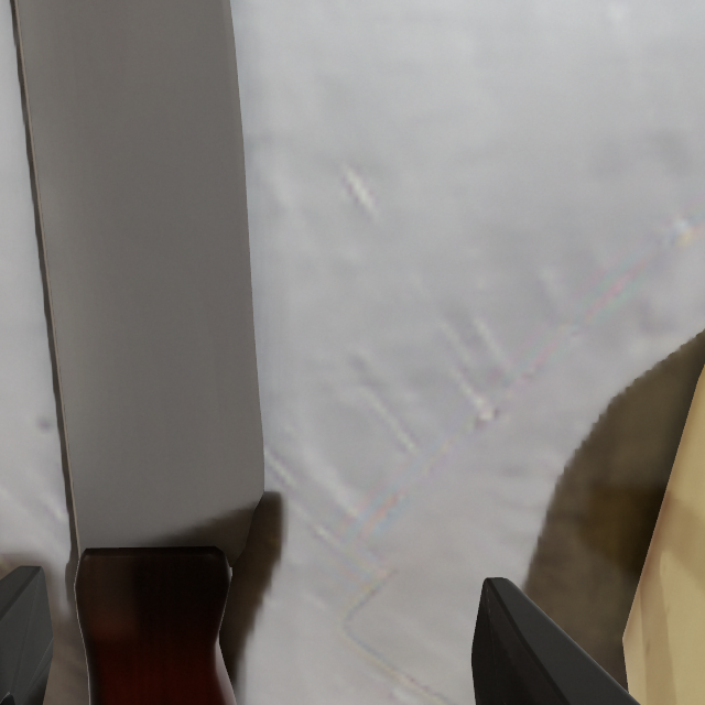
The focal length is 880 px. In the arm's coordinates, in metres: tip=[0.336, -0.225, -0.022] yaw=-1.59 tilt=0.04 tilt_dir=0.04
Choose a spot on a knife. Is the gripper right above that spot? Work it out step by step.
Knife: pixel (169, 407)
Going straight down, the gripper lands at: (280, 375)
Error right in the image ~ -0.020 m
Error up in the image ~ -0.004 m
Image right, in the arm's axes = (cos(yaw), sin(yaw)) = (cos(-1.59), sin(-1.59)) = (-0.019, -1.000)
Image up, in the arm's axes = (-sin(yaw), cos(yaw)) = (1.000, -0.019)
Move = error right * image right + error up * image up = -0.020 * (-0.019, -1.000) + (-0.004) * (1.000, -0.019) = (-0.004, 0.020) m
New position = tip + move = (0.336, -0.225) + (-0.004, 0.020) = (0.332, -0.205) m
Distance to move = sqrt((-0.004)**2 + 0.020**2) = 0.02040 m
Lined up (within 0.02 m)? 0.02040 >= 0.02, so no
